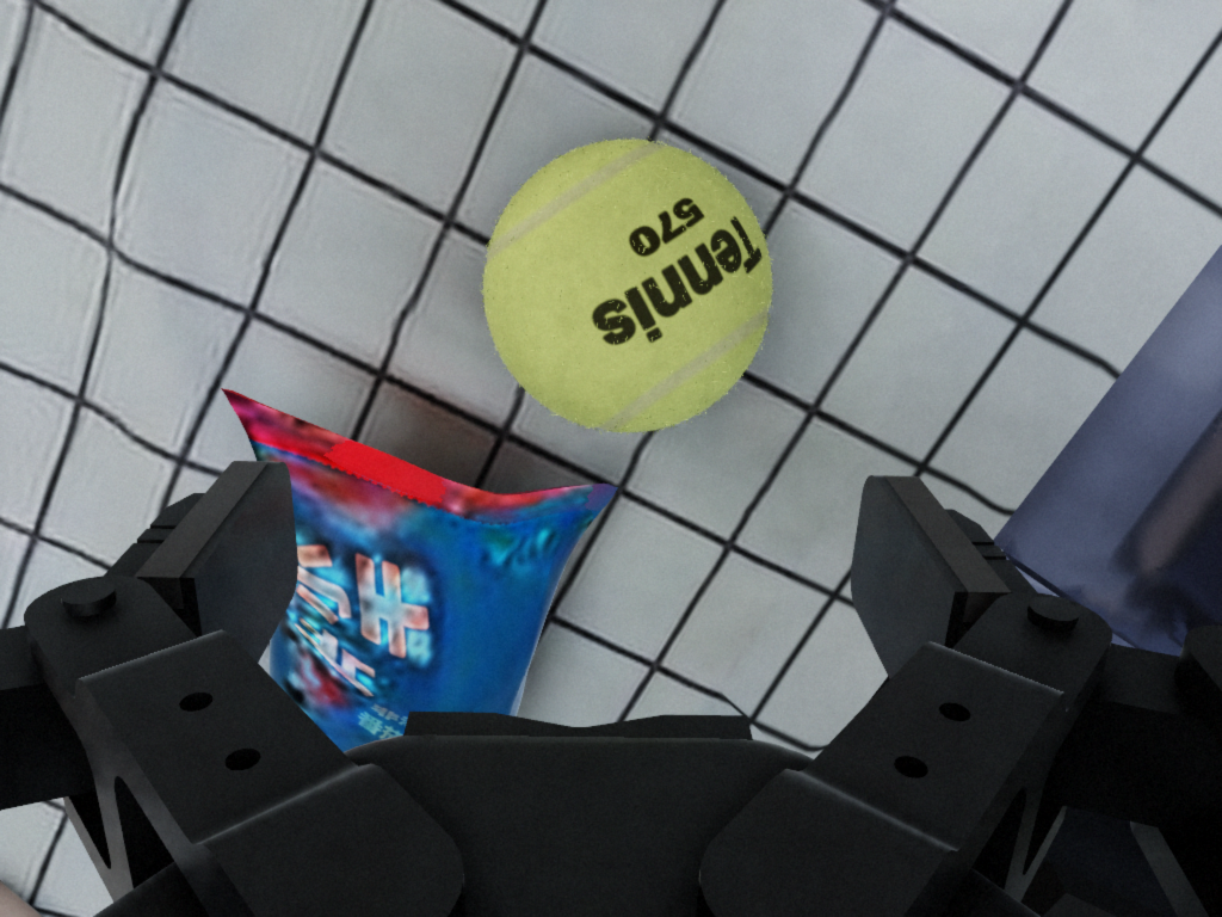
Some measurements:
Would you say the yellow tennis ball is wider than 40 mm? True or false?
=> true
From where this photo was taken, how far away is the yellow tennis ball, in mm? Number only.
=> 199
